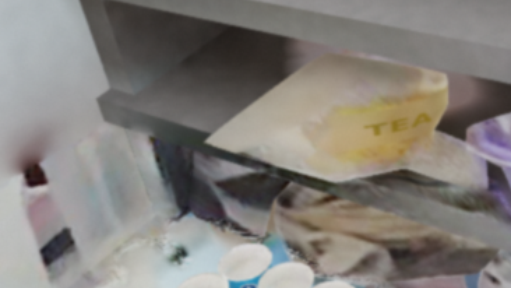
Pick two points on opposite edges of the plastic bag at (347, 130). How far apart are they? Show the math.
Physical size ~ 14.4 cm
Edge pixels: (345, 180), (352, 55)
Size in pixels = sqrt((352 - 345)**2 + (180 - 55)**2) = 125 px
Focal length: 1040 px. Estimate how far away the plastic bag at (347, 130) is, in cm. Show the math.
Distance = focal length * physical size / size in pixels = 1040 * 14.4 / 125 = 119.8 cm
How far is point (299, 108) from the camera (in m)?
1.218
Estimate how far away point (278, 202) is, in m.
1.445
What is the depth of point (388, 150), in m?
1.162
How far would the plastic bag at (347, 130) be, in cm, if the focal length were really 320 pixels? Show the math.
Distance = focal length * physical size / size in pixels = 320 * 14.4 / 125 = 36.9 cm
